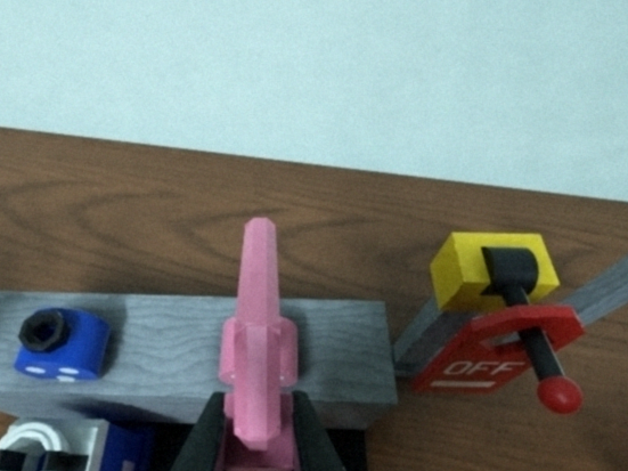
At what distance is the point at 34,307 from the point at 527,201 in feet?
1.420

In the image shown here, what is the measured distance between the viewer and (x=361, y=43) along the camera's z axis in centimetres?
32.5

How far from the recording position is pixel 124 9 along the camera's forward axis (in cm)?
31.4

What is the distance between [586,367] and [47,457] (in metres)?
0.368

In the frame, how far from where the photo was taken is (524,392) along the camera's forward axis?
12.24 inches

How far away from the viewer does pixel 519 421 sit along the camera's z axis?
0.978 feet

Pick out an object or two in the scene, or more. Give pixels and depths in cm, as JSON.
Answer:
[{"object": "tag", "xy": [563, 326], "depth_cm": 16.2}]

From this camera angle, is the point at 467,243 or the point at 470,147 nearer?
the point at 467,243

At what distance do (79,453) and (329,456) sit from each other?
170mm

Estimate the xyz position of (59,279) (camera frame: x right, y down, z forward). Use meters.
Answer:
(-0.224, 0.039, 0.323)

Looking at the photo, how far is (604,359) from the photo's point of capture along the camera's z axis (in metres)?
0.333

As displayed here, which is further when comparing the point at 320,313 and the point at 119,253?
the point at 119,253

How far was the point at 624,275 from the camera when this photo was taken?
0.664ft

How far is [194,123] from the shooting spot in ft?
1.317

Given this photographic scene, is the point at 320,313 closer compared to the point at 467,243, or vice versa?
the point at 467,243

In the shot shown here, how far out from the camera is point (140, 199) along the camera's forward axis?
0.382m

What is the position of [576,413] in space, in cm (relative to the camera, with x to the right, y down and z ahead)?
(18.8, 13.0, 30.6)

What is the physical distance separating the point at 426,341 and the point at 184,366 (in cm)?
15.2
